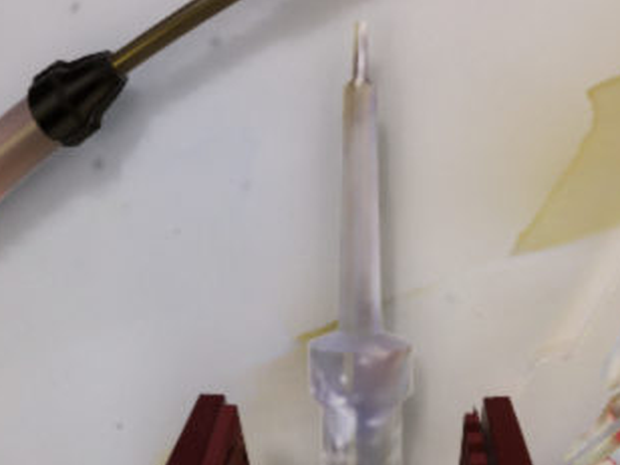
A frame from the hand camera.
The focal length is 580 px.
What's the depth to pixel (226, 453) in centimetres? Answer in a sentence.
I'd estimate 7.4cm.
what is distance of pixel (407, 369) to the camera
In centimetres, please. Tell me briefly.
8.8cm.
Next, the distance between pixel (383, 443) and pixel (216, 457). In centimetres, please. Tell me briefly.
About 2.8cm.
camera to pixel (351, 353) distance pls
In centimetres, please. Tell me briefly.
About 8.4cm from the camera.
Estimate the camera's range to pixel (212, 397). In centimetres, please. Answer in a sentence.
It's 8.2cm away.
